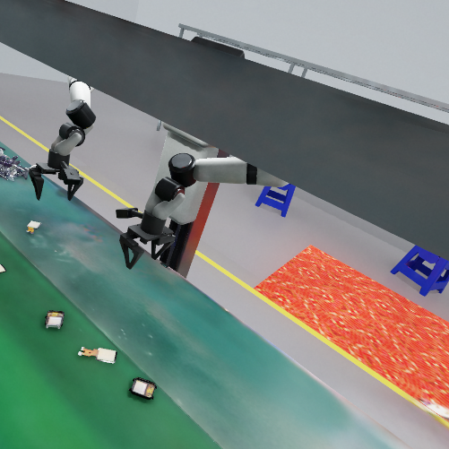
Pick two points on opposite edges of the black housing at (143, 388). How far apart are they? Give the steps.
Actual size ≈ 4.6 cm
Endpoints: (132, 384), (153, 392)
Size in pixels = sqrt((153 - 132)^2 + (392 - 384)^2) = 22 px
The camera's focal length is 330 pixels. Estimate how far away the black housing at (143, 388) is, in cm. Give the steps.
Distance from the camera = focal length * actual size / size in pixels = 330 * 4.6 / 22 = 69.0 cm
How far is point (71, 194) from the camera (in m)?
1.018
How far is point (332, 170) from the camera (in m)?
0.590
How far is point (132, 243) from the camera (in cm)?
77.3
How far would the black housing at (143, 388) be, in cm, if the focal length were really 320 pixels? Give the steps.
Distance from the camera = focal length * actual size / size in pixels = 320 * 4.6 / 22 = 66.9 cm
